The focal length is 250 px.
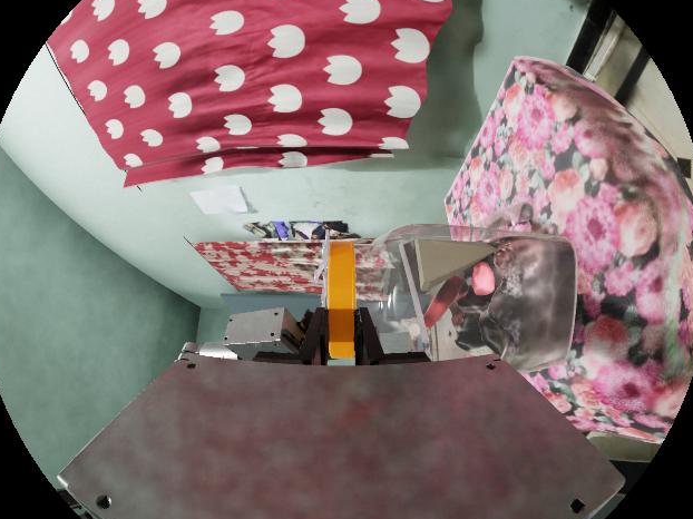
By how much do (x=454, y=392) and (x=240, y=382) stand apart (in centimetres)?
7.5

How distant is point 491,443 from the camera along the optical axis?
0.05 meters

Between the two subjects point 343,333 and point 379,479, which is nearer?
point 379,479

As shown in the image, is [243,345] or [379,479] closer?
[379,479]

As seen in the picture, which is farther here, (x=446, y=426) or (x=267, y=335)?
(x=267, y=335)

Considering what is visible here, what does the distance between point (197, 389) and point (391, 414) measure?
66 millimetres

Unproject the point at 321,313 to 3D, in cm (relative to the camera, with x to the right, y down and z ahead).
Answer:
(-1.7, 3.8, 17.4)

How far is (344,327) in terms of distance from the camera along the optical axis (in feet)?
0.61

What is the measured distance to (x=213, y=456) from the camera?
0.04 m

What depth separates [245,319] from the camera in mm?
286

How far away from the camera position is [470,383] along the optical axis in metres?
0.08

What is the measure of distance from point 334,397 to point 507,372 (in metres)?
0.07

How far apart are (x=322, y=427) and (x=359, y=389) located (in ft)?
0.07

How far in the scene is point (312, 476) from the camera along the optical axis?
4.3cm

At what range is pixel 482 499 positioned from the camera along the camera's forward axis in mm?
31

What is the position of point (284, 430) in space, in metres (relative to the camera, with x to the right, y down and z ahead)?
(-0.017, 0.048, 0.058)

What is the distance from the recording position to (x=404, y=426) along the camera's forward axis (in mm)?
60
